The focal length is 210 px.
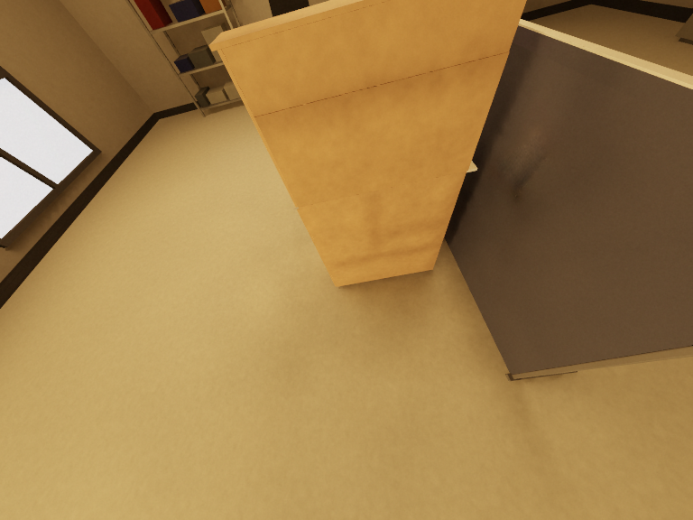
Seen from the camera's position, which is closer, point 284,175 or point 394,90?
point 394,90

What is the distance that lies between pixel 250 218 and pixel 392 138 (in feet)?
5.166

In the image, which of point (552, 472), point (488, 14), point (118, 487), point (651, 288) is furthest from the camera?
point (118, 487)

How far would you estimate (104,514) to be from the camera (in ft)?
3.041

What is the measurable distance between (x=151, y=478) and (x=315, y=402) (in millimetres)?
815

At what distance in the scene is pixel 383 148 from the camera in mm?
619

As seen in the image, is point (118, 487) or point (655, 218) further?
point (118, 487)

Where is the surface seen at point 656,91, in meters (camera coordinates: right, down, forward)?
(0.595, -0.323, 0.403)

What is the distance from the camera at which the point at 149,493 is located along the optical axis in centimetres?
93.9

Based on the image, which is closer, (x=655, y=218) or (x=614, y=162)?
(x=655, y=218)

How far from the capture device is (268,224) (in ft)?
5.749

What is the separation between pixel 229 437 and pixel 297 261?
39.04 inches

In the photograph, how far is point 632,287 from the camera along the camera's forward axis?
48.0 centimetres

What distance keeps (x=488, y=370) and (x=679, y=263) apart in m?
0.752

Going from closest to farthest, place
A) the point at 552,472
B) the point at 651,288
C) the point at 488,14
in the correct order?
1. the point at 488,14
2. the point at 651,288
3. the point at 552,472

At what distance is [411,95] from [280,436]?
1.381m

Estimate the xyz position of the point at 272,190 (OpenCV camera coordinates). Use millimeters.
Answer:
(-710, -667, 2001)

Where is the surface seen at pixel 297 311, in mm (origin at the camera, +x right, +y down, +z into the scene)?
(-302, 313, 1288)

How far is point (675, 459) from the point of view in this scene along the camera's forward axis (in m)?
0.739

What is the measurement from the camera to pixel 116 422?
1121 mm

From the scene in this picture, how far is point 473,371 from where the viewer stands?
974 millimetres

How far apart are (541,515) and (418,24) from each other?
1483mm

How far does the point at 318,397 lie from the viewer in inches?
40.30
